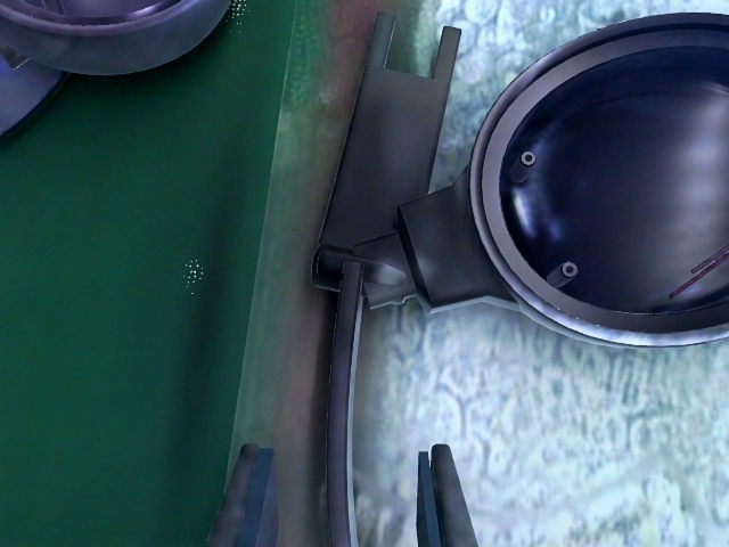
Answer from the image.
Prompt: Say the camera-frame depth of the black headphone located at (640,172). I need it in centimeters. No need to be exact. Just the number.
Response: 20

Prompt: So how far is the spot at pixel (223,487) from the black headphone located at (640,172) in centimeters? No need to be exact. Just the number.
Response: 14

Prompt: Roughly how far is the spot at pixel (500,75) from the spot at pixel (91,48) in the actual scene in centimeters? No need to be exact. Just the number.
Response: 11

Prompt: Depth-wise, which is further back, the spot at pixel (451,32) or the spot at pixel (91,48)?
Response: spot at pixel (451,32)

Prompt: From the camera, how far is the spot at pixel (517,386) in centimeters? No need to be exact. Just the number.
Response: 19

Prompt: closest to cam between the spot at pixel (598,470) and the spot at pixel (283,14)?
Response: spot at pixel (598,470)

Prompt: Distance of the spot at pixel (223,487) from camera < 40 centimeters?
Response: yep

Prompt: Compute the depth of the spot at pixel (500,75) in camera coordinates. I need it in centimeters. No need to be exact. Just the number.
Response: 21

